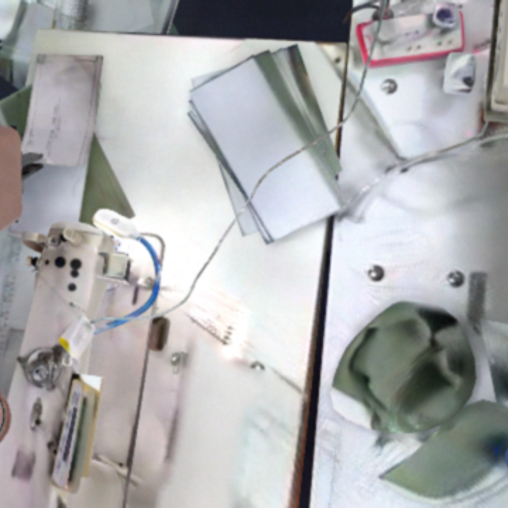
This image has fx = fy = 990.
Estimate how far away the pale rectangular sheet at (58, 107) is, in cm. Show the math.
Real size: about 11.9 cm
Endpoints: (29, 103), (95, 113)
Apparent size = sqrt((95 - 29)^2 + (113 - 103)^2) = 67 px
Distance = focal length * real size / apparent size = 990 * 11.9 / 67 = 175.8 cm
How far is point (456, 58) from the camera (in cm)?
153.1
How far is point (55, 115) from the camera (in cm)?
169.5
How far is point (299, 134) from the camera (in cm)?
159.3
